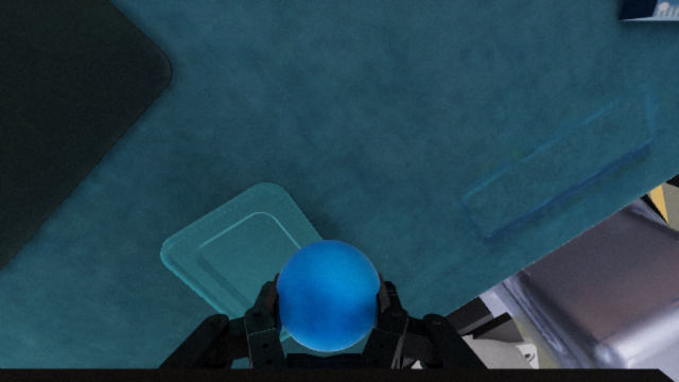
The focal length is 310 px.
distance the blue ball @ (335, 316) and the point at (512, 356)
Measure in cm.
28.5cm.
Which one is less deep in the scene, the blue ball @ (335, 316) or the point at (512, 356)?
The blue ball @ (335, 316).
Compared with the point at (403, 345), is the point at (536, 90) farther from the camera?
Yes.
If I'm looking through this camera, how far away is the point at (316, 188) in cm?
24.9cm.
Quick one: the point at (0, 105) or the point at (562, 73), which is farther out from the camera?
The point at (562, 73).
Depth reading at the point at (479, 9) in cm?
21.1cm.
